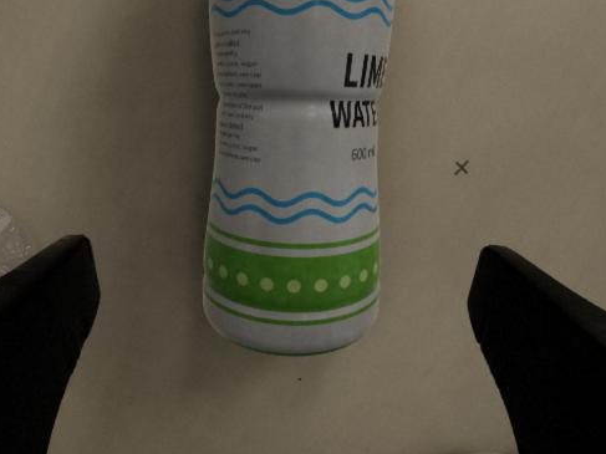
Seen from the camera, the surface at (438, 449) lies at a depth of 27.9 cm.
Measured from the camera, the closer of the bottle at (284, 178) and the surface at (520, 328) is the surface at (520, 328).
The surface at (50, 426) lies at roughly 9.3 cm from the camera.
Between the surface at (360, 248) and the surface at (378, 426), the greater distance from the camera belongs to the surface at (378, 426).
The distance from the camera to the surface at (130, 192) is 22.3 cm.
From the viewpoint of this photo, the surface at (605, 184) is 23.1 cm away.
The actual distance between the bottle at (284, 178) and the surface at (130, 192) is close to 10.0 cm.
